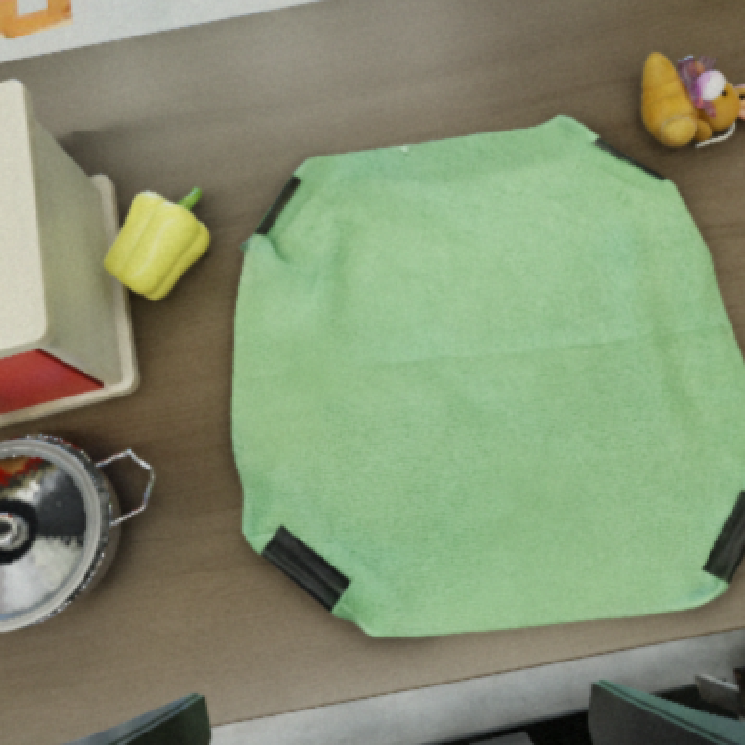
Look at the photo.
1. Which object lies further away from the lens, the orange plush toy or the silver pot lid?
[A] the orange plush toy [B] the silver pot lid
[A]
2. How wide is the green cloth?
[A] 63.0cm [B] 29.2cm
[B]
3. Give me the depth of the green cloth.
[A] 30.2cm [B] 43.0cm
[B]
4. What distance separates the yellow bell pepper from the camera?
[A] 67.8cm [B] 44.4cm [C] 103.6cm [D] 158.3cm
[B]
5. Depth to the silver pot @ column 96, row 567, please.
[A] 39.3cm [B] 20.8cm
[A]
